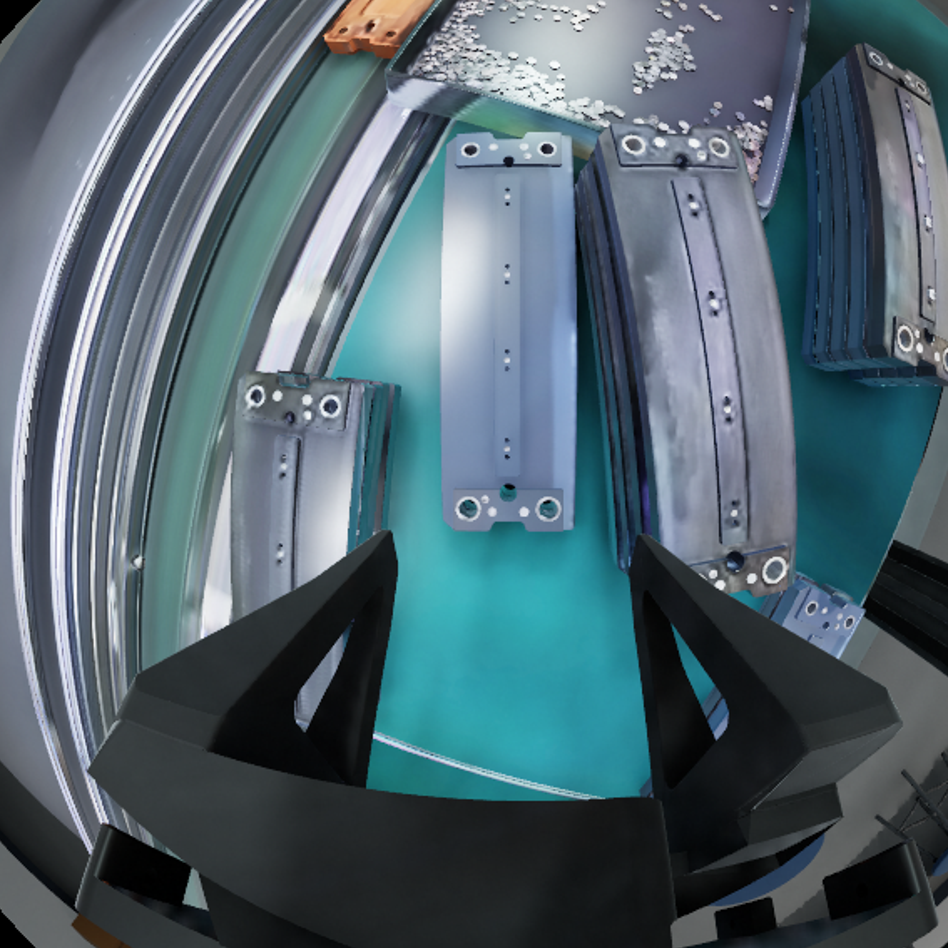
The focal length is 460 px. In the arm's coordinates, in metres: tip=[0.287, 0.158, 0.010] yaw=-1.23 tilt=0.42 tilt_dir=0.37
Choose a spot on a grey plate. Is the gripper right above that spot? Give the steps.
Grey plate: pixel (656, 179)
Spot straight below the gripper: (517, 501)
Error right in the image ≈ 0.044 m
Error up in the image ≈ 0.115 m
Image right, in the arm's axes = (cos(yaw), sin(yaw)) = (cos(-1.23), sin(-1.23)) = (0.334, -0.942)
Image up, in the arm's axes = (-sin(yaw), cos(yaw)) = (0.942, 0.334)
Move = error right × image right + error up × image up = 0.044 × (0.334, -0.942) + 0.115 × (0.942, 0.334) = (0.123, -0.003) m
Target = tip + move = (0.287, 0.158) + (0.123, -0.003) = (0.410, 0.155) m
Length of the move = √(0.123² + (-0.003)²) = 0.123 m
Lined up (within 0.02 m)? 0.123 ≥ 0.02, so no
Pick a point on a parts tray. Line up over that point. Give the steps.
Parts tray: pixel (744, 52)
Spot straight below the gripper: (517, 501)
Error right in the image ≈ 0.123 m
Error up in the image ≈ 0.249 m
Image right, in the arm's axes = (cos(yaw), sin(yaw)) = (cos(-1.23), sin(-1.23)) = (0.334, -0.942)
Image up, in the arm's axes = (-sin(yaw), cos(yaw)) = (0.942, 0.334)
Move = error right × image right + error up × image up = 0.123 × (0.334, -0.942) + 0.249 × (0.942, 0.334) = (0.276, -0.033) m
Target = tip + move = (0.287, 0.158) + (0.276, -0.033) = (0.563, 0.125) m
Length of the move = √(0.276² + (-0.033)²) = 0.278 m
Lined up before moving (within 0.02 m)? 0.278 ≥ 0.02, so no
